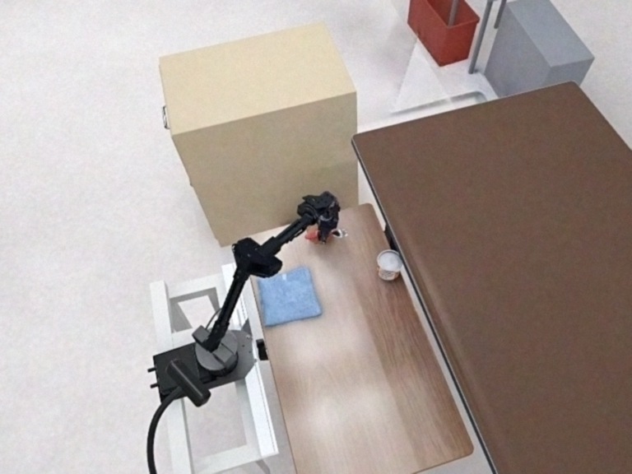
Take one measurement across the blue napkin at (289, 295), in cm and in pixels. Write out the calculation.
Real size ~ 14.9 cm
Edges: (260, 302), (314, 290)
Size in the image = sqrt((314 - 260)**2 + (302 - 290)**2) = 55 px
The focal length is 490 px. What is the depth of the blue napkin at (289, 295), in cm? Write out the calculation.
Distance from the camera = focal length * real size / size in the image = 490 * 14.9 / 55 = 132.7 cm
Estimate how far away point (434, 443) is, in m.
1.12
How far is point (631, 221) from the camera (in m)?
1.27
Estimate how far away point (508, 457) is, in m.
1.00
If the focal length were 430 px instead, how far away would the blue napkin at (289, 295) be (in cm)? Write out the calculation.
Distance from the camera = focal length * real size / size in the image = 430 * 14.9 / 55 = 116.5 cm
